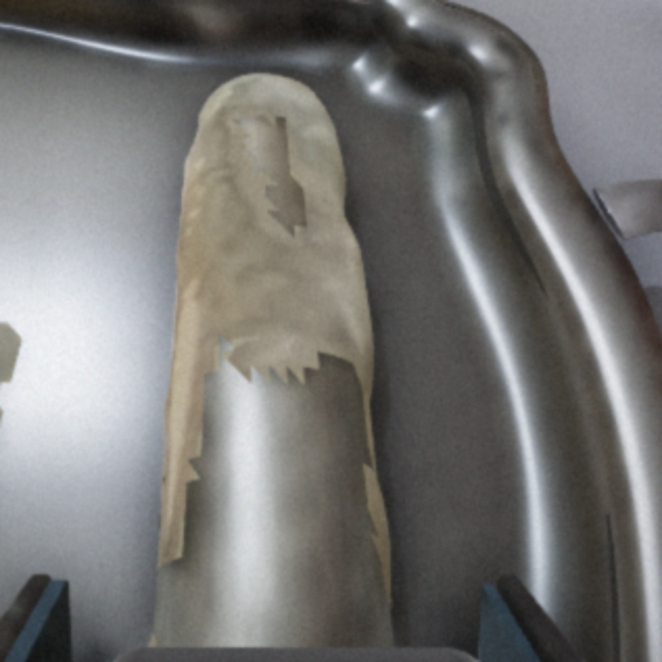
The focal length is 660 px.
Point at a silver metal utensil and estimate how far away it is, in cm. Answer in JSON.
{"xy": [291, 374], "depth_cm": 13.7}
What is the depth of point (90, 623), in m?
0.133
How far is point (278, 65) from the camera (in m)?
0.232
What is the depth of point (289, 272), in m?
0.153
